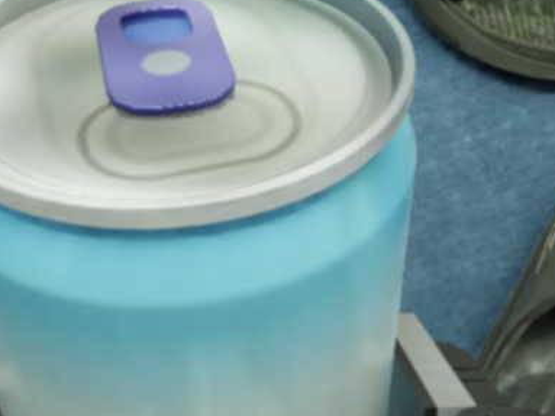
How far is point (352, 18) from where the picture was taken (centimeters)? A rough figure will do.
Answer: It's 11cm away.
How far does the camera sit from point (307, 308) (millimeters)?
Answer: Somewhere near 93mm.
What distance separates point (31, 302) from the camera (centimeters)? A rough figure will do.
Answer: Point (31, 302) sits about 9cm away.
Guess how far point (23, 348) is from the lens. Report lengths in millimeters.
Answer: Its depth is about 96mm.
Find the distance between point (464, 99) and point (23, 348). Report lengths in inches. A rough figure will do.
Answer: Just about 16in.
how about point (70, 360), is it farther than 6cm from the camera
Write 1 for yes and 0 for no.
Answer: 1
